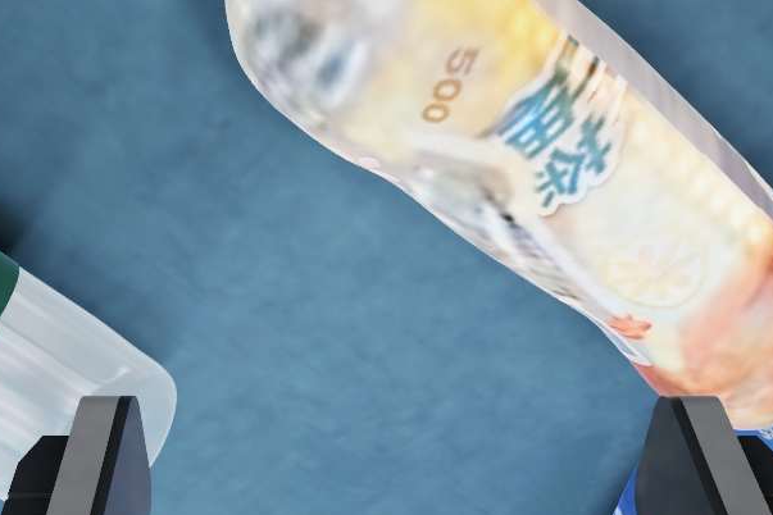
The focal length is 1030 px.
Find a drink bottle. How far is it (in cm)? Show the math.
Pixel: (732, 301)
Endpoints: (483, 251), (633, 49)
Size in the image = √((633 − 483)² + (251 − 49)²) = 252 px
True size ≈ 5.8 cm
Distance = focal length × true size ÷ size in the image = 1030 × 5.8 ÷ 252 = 23.7 cm
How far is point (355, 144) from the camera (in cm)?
23.5
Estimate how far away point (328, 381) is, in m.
0.357
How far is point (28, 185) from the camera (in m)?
0.306
